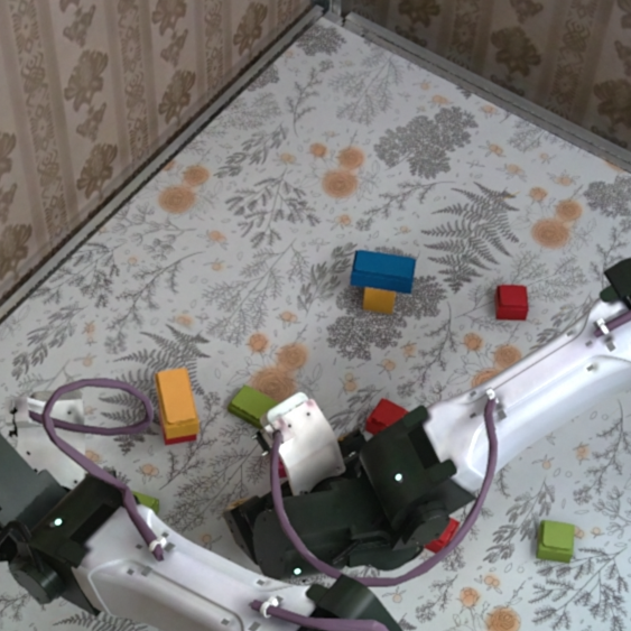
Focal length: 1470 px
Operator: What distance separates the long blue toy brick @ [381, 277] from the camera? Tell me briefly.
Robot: Depth: 1.49m.
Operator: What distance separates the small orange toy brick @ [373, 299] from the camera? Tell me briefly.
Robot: Depth: 1.52m.
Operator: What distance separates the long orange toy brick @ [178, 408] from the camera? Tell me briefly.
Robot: Depth: 1.38m.
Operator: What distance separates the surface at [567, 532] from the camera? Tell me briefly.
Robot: Depth: 1.36m.
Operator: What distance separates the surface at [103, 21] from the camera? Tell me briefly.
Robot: Depth: 1.48m.
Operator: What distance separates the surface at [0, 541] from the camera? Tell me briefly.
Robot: Depth: 1.01m.
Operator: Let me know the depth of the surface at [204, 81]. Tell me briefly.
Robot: Estimated at 1.72m.
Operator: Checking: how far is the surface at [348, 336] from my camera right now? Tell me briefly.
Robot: Somewhere near 1.52m.
